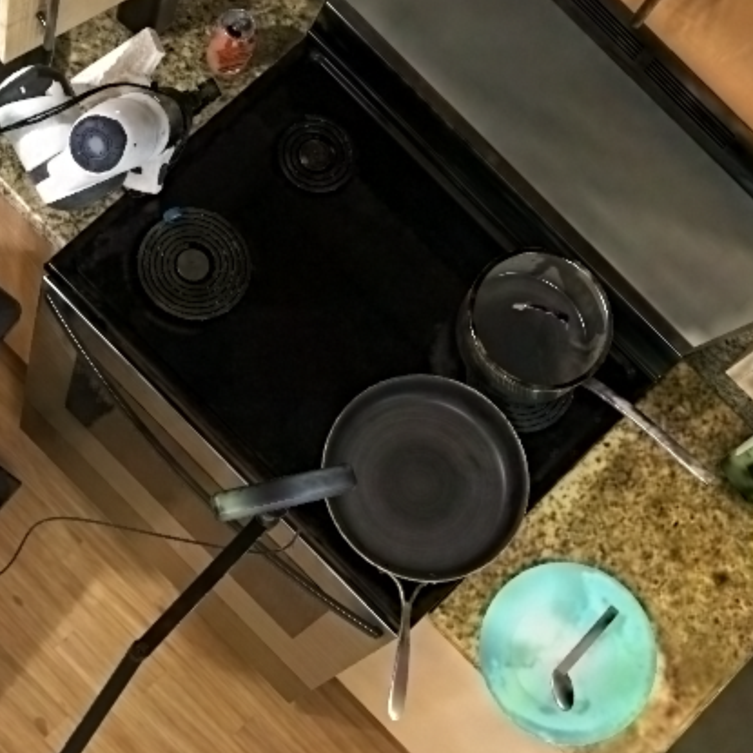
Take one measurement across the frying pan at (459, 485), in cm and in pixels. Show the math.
Actual span ≈ 25.5 cm
Edge pixels: (363, 557), (525, 511)
Apparent span = √((525 − 363)² + (557 − 511)²) = 168 px
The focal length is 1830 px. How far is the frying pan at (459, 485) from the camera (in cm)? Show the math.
Distance = focal length × actual span / apparent span = 1830 × 25.5 / 168 = 277.8 cm
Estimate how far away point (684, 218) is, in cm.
195.5
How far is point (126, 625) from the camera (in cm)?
358.8
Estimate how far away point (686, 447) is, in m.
2.854
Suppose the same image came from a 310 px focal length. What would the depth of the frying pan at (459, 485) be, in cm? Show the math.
Distance = focal length × actual span / apparent span = 310 × 25.5 / 168 = 47.1 cm
